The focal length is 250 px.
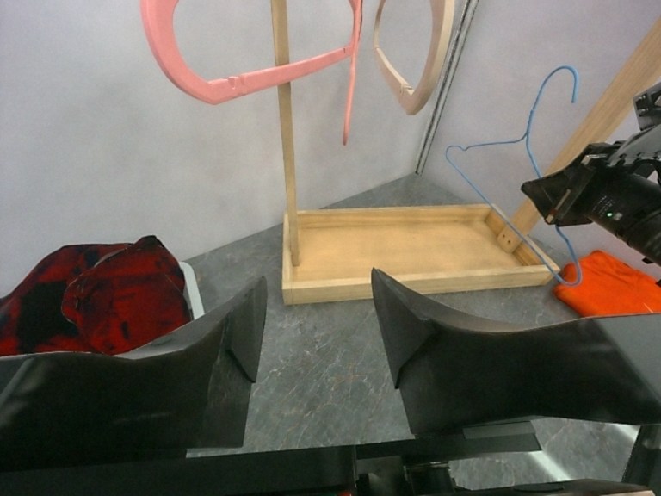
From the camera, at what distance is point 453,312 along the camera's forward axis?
82 millimetres

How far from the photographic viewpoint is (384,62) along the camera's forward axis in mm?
323

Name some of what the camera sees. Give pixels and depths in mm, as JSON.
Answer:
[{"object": "thin blue hanger", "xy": [527, 139], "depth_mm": 386}, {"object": "beige hanger", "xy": [396, 84], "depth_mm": 242}, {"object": "thick pink hanger", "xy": [190, 85], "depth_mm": 170}, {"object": "thin pink hanger", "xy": [347, 114], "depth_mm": 184}]

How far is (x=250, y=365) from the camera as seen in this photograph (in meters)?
0.110

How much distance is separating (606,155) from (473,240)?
1.273 ft

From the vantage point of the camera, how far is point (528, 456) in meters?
0.333

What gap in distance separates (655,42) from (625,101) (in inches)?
2.75

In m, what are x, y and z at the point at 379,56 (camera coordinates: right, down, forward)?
(0.072, -0.285, 0.367)

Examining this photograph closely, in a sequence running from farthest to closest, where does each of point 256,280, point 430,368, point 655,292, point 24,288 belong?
point 655,292 → point 24,288 → point 256,280 → point 430,368

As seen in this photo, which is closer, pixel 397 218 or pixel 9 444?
pixel 9 444

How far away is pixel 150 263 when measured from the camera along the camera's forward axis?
34.3cm

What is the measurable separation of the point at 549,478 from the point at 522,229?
1.448ft

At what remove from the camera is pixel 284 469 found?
24 millimetres

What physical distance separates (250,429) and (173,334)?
1.155ft

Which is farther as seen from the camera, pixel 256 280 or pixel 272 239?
pixel 272 239

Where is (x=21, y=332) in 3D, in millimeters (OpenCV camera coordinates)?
(-340, 93, 271)

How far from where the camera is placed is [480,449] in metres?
0.064

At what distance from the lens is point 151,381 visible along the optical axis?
2.00 inches
